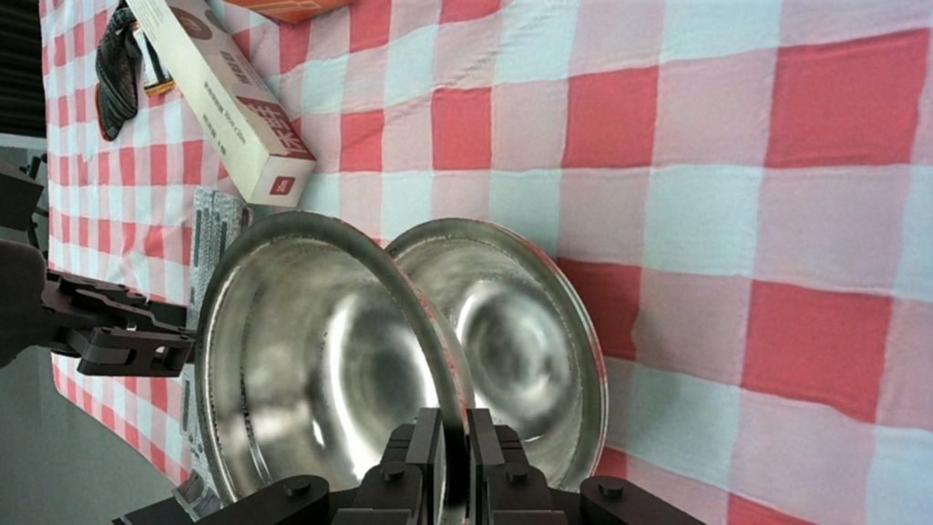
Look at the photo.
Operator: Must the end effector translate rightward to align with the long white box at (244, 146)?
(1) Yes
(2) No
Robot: 2
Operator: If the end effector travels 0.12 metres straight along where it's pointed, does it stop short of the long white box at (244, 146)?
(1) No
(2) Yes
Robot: 2
